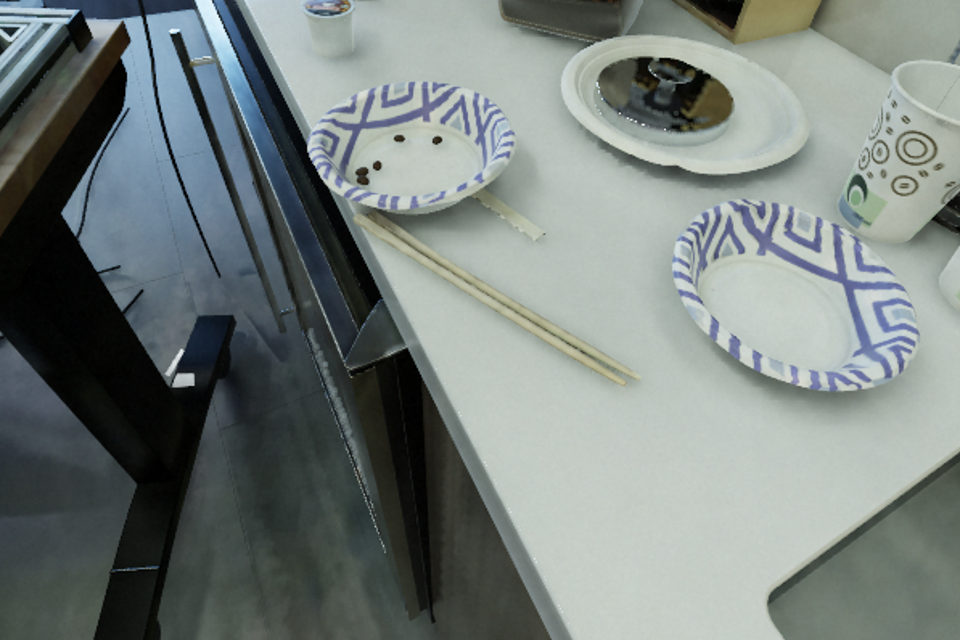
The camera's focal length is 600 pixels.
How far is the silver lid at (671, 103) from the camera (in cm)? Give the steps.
Physical size ≈ 12.7 cm
Endpoints: (596, 78), (729, 123)
Apparent size = √((729 - 596)² + (123 - 78)²) = 140 px
Distance from the camera = focal length × physical size / apparent size = 600 × 12.7 / 140 = 54.4 cm
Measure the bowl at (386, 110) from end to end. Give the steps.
Physical size ≈ 15.0 cm
Endpoints: (307, 147), (515, 147)
Apparent size = 515 - 307 = 208 px
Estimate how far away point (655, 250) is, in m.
0.439
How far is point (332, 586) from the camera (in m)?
1.025
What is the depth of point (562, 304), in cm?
39.6
